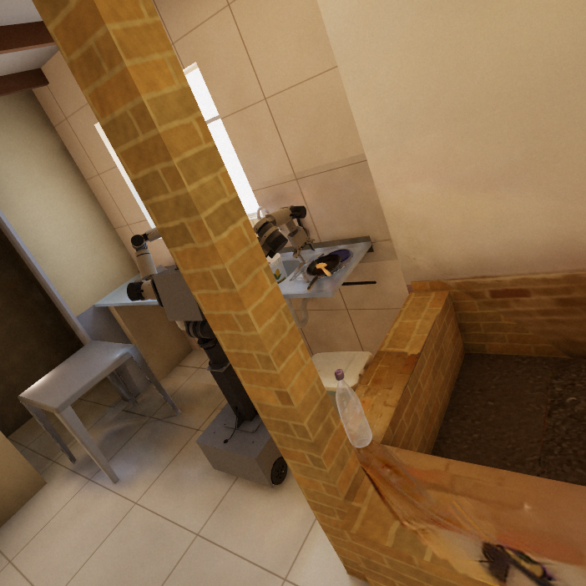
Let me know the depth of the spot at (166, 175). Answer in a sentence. The spot at (166, 175) has a depth from the camera of 1.00 metres.
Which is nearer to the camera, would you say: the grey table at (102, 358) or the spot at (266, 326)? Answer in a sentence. Comparing how far the grey table at (102, 358) and the spot at (266, 326) are from the camera, the nearer is the spot at (266, 326).
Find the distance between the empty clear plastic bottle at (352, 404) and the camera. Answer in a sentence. Seen from the camera, the empty clear plastic bottle at (352, 404) lies at a depth of 1.53 metres.
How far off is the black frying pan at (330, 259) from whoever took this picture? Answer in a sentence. The distance between the lens and the black frying pan at (330, 259) is 2.35 metres.
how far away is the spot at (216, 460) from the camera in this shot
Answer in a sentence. In camera coordinates, the spot at (216, 460) has a depth of 2.48 metres.
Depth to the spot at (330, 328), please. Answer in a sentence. In camera coordinates, the spot at (330, 328) has a depth of 2.99 metres.
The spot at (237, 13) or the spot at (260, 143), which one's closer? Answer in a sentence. In the depth comparison of the spot at (260, 143) and the spot at (237, 13), the closer one is the spot at (237, 13).
